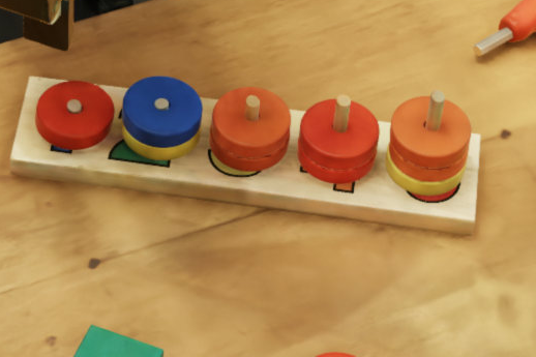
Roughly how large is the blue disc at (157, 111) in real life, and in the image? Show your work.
Physical span ≈ 3.7 cm
Endpoints: (122, 111), (202, 111)
Apparent span = 202 − 122 = 80 px
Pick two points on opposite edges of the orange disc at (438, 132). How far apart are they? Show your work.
Physical span ≈ 3.6 cm
Endpoints: (390, 132), (470, 132)
Apparent span = 470 − 390 = 80 px
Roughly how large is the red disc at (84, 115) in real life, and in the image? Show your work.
Physical span ≈ 3.6 cm
Endpoints: (35, 115), (113, 115)
Apparent span = 113 − 35 = 78 px
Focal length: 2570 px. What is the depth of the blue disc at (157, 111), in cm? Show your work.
Distance = focal length × physical span ÷ apparent span = 2570 × 3.7 ÷ 80 = 118.9 cm
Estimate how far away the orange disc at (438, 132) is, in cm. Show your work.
Distance = focal length × physical span ÷ apparent span = 2570 × 3.6 ÷ 80 = 115.7 cm
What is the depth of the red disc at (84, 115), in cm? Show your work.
Distance = focal length × physical span ÷ apparent span = 2570 × 3.6 ÷ 78 = 118.6 cm
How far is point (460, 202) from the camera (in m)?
1.170
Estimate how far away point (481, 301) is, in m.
1.149
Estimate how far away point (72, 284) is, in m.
1.147
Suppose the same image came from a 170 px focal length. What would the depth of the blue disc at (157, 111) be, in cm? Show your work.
Distance = focal length × physical span ÷ apparent span = 170 × 3.7 ÷ 80 = 7.9 cm
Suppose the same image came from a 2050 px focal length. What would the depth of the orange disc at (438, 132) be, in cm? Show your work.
Distance = focal length × physical span ÷ apparent span = 2050 × 3.6 ÷ 80 = 92.2 cm
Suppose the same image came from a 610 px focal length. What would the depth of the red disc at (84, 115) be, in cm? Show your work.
Distance = focal length × physical span ÷ apparent span = 610 × 3.6 ÷ 78 = 28.2 cm
